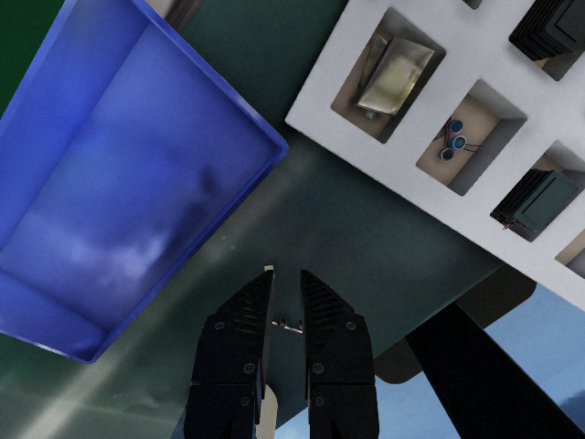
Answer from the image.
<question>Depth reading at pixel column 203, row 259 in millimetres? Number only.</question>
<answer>209</answer>
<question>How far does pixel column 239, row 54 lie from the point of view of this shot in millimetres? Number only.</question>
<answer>161</answer>
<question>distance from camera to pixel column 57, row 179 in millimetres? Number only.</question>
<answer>183</answer>
